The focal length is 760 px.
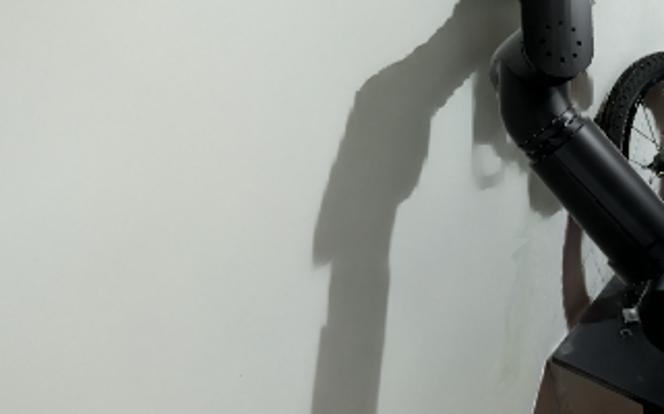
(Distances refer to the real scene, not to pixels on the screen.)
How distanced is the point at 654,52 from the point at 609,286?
42.6 cm

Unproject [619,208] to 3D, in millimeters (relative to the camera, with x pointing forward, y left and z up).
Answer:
(780, -316, 2)

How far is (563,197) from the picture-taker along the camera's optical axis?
80.7 cm

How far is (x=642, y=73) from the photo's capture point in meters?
1.228

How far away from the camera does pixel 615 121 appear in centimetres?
119.5

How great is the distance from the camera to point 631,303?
1.324 metres

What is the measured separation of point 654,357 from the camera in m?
1.238

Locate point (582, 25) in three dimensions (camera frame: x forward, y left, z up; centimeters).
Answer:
(75.9, -27.7, 18.9)

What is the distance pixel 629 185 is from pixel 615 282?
0.659 metres

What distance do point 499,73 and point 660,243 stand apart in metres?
0.243

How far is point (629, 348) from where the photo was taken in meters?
1.265

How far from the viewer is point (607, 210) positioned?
784mm

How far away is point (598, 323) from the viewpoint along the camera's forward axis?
4.340ft

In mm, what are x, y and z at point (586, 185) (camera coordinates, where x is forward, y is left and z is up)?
(783, -284, 25)

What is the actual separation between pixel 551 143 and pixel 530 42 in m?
0.111

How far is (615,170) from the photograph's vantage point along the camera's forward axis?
2.562ft
